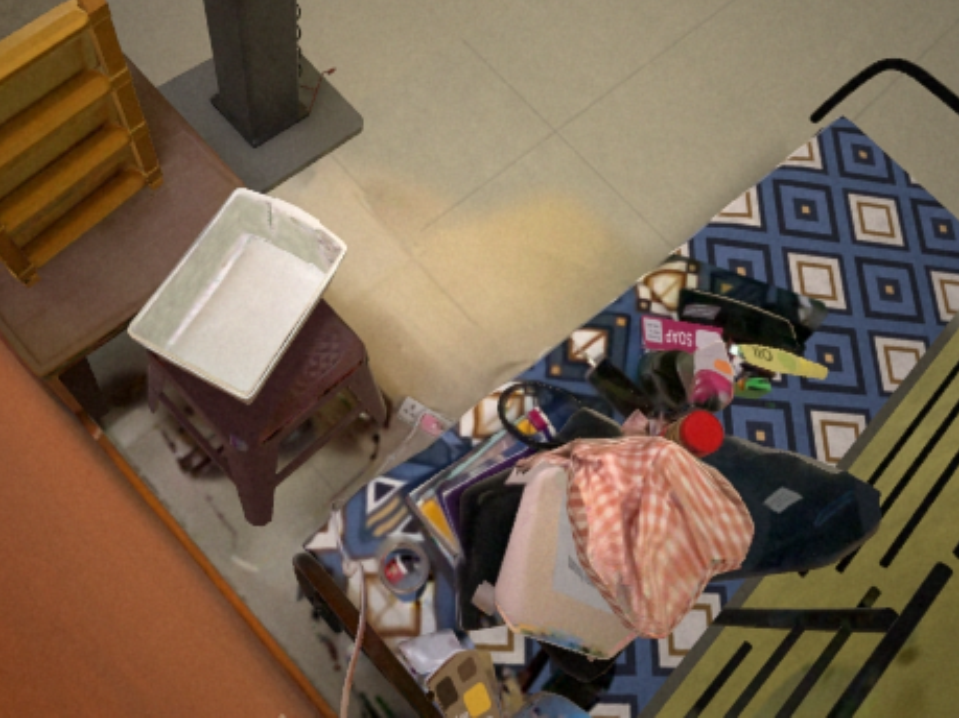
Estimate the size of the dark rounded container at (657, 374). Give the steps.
Actual size ~ 13.0 cm
Edge pixels: (646, 394), (688, 352)
Apparent size = sqrt((688 - 646)**2 + (394 - 352)**2) = 59 px
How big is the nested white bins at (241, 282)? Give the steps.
Actual size ~ 35.7 cm
Edge pixels: (185, 367), (293, 204)
Apparent size = sqrt((293 - 185)**2 + (367 - 204)**2) = 196 px
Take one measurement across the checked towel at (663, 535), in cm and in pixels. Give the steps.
Actual size ~ 31.3 cm
Edge pixels: (595, 438), (701, 590)
Apparent size = sqrt((701 - 595)**2 + (590 - 438)**2) = 185 px
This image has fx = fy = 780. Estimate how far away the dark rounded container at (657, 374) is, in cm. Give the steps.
Depth = focal length * actual size / apparent size = 780 * 13.0 / 59 = 171.9 cm
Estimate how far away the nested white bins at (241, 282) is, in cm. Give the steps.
Depth = focal length * actual size / apparent size = 780 * 35.7 / 196 = 142.1 cm
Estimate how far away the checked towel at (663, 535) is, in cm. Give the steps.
Depth = focal length * actual size / apparent size = 780 * 31.3 / 185 = 132.0 cm
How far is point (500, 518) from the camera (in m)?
1.412
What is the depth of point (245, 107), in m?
2.020
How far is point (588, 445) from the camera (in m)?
1.380
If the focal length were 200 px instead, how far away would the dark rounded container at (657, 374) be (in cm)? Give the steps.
Depth = focal length * actual size / apparent size = 200 * 13.0 / 59 = 44.1 cm
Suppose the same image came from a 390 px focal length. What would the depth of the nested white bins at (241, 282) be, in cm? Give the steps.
Depth = focal length * actual size / apparent size = 390 * 35.7 / 196 = 71.0 cm
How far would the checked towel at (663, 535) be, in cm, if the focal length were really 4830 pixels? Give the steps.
Depth = focal length * actual size / apparent size = 4830 * 31.3 / 185 = 817.2 cm
